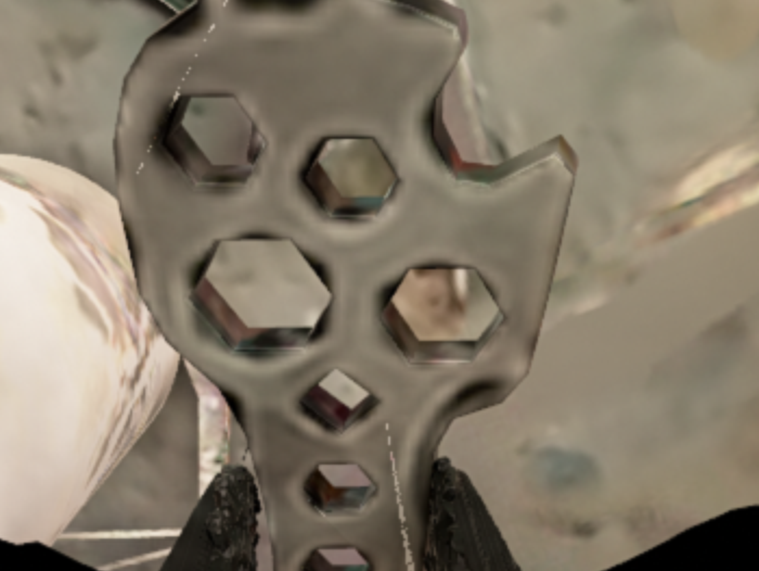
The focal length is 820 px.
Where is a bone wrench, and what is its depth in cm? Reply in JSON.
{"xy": [380, 40], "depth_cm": 8.0}
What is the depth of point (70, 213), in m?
0.22
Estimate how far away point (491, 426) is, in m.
0.27
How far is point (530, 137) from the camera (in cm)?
25.2
